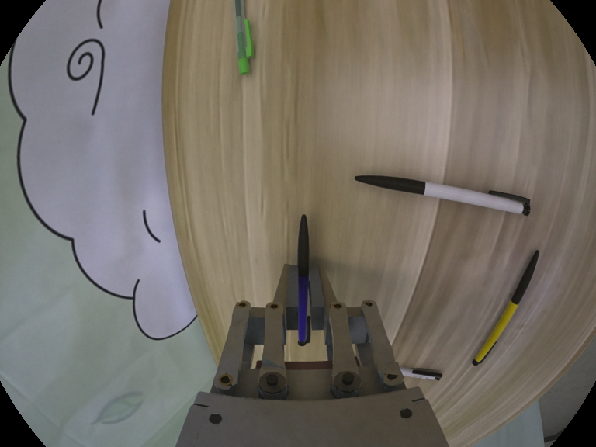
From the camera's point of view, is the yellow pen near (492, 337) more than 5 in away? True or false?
True
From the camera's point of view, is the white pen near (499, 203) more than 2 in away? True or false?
True
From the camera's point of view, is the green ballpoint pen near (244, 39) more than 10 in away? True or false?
False
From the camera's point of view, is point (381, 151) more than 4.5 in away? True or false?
True
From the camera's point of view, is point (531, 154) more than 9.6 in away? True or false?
False
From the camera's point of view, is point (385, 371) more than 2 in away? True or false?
True
